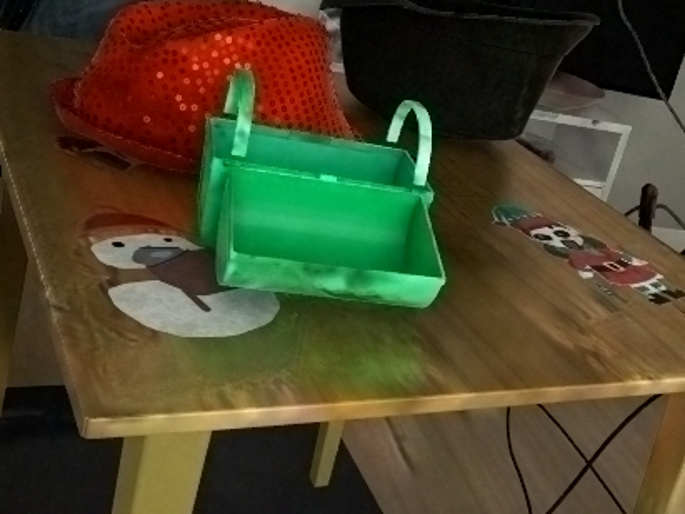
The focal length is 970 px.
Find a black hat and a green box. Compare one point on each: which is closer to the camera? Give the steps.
Black hat: pixel (434, 47), depth ≈ 88.8 cm
Green box: pixel (314, 221), depth ≈ 58.2 cm
Depths: 58.2 < 88.8
Answer: green box
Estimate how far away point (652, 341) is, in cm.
61.8
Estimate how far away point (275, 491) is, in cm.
119.1
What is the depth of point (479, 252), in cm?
68.3
